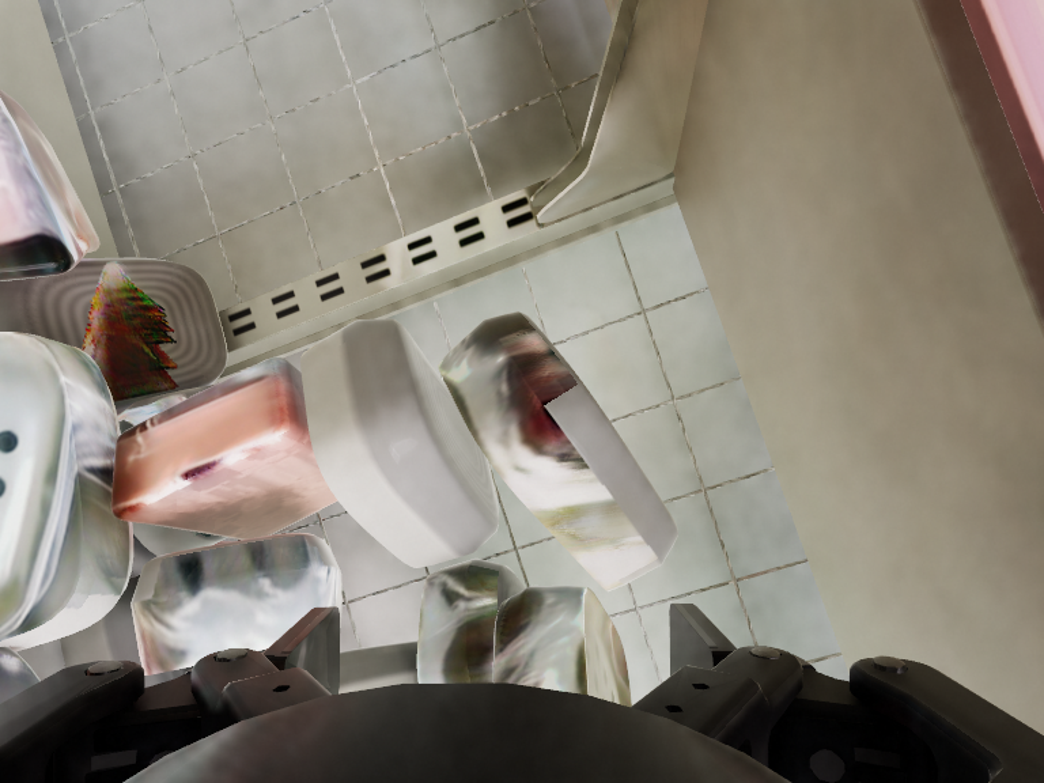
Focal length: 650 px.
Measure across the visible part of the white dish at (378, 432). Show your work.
Real size: about 12.4 cm
Opposite edges: (330, 334), (455, 558)
Size in pixels = sqrt((455 - 330)^2 + (558 - 334)^2) = 257 px
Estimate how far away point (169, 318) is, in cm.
39.1
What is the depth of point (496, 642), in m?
0.303
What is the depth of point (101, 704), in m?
0.099
